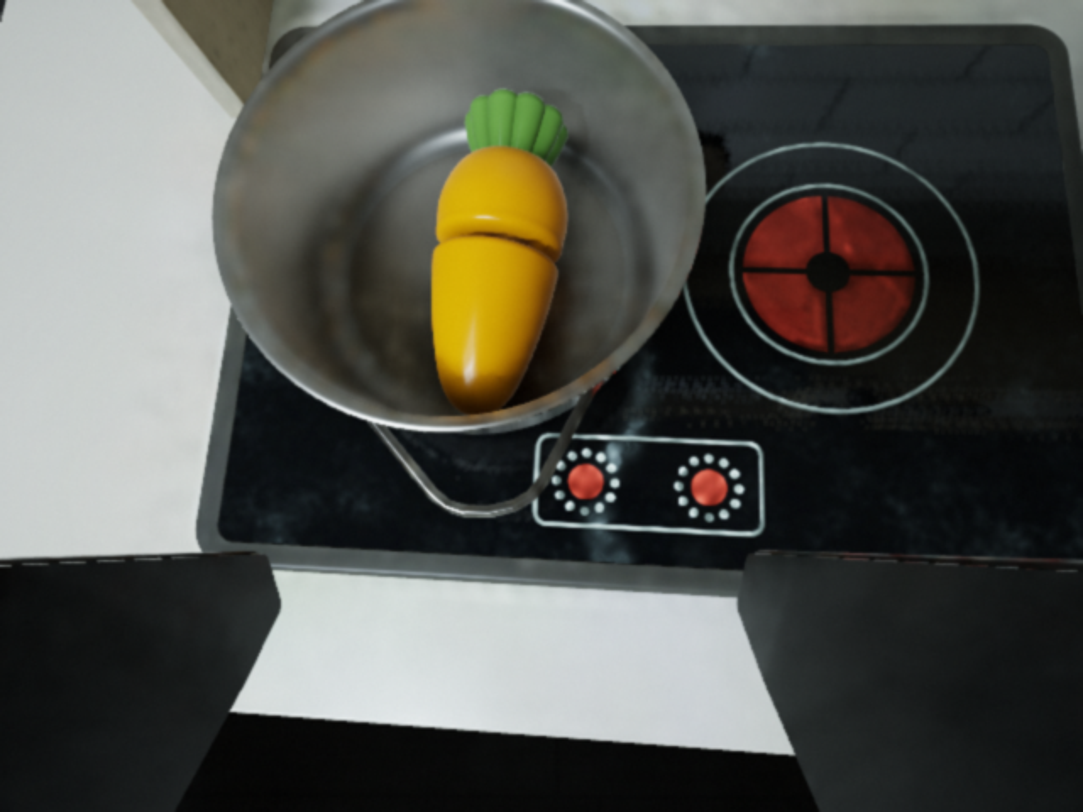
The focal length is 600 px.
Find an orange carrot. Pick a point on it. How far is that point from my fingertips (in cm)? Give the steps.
Where the fingertips would meet: pixel (507, 577), depth ≈ 9.4 cm
Orange carrot: pixel (486, 230), depth ≈ 16.1 cm
Forward = object depth - fingertip depth = 16.1 - 9.4 = 6.7 cm
Right of the fingertips ≈ -1.0 cm
Down from the fingertips ≈ -7.5 cm
Total distance = √(forward² + right² + down²) = √(6.7² + (-1.0)² + (-7.5)²) = 10.1 cm
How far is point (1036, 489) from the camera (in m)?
0.174
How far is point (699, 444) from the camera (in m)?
0.182
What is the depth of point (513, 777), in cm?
68.0
